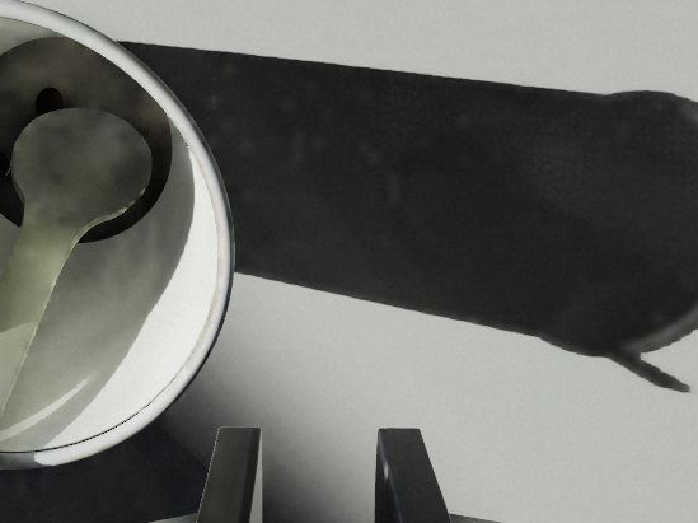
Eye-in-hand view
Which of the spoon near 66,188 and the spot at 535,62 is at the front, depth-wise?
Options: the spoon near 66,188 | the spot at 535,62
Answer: the spoon near 66,188
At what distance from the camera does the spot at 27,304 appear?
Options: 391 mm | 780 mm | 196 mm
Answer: 196 mm
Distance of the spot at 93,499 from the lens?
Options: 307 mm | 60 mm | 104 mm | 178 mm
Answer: 307 mm
